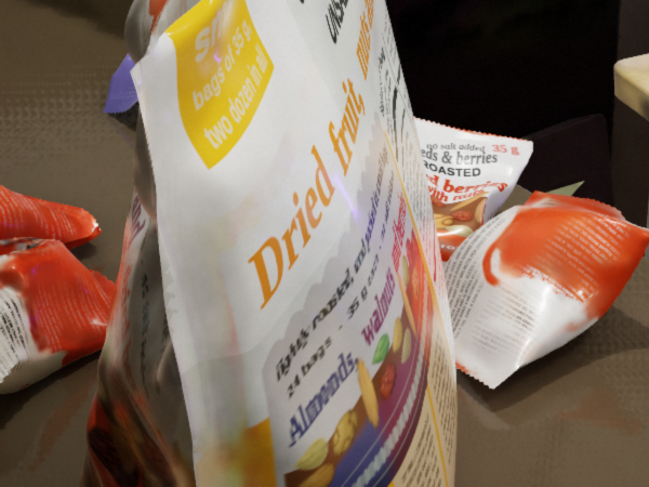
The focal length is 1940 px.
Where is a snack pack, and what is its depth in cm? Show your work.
Location: (495, 285)
Opposite edges: (502, 212), (581, 332)
Size in pixels = sqrt((581 - 502)**2 + (332 - 212)**2) = 144 px
True size ~ 6.2 cm
Depth = focal length * true size / size in pixels = 1940 * 6.2 / 144 = 83.5 cm
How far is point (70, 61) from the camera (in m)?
1.05
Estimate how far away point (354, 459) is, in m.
0.53
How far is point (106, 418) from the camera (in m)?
0.58
